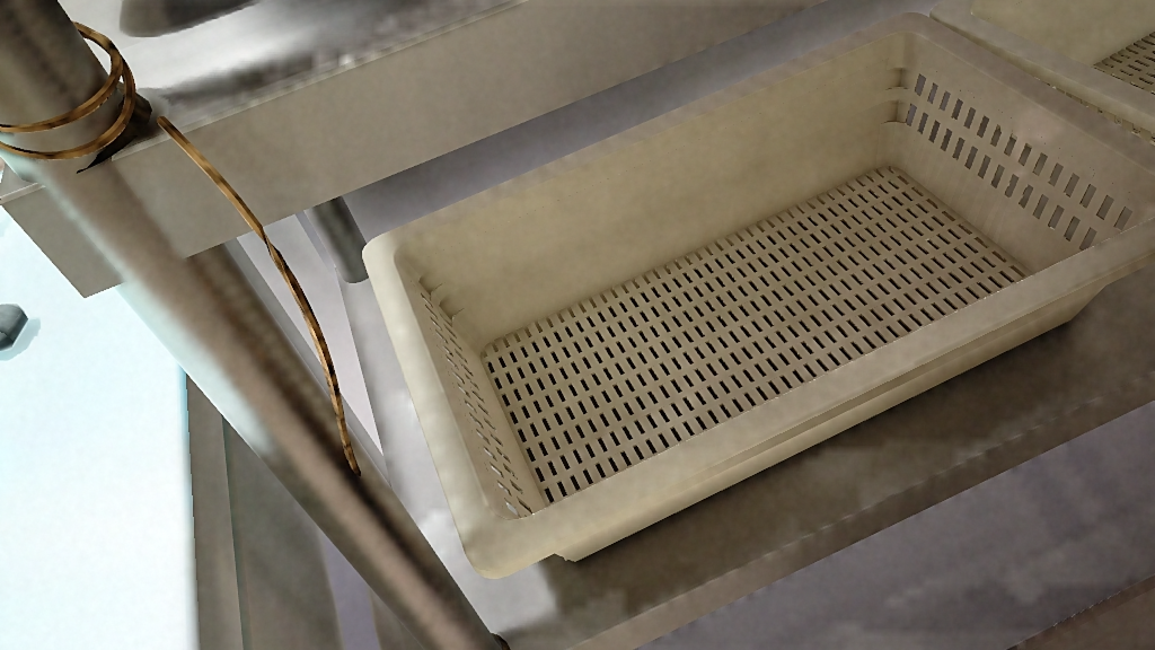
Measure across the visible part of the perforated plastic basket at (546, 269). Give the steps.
True span ~ 53.9 cm
Opposite edges: (419, 422), (1118, 125)
Span in the image = sqrt((1118 - 419)**2 + (422 - 125)**2) = 759 px
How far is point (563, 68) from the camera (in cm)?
29.4
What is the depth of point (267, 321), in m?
0.331
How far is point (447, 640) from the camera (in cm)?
50.0
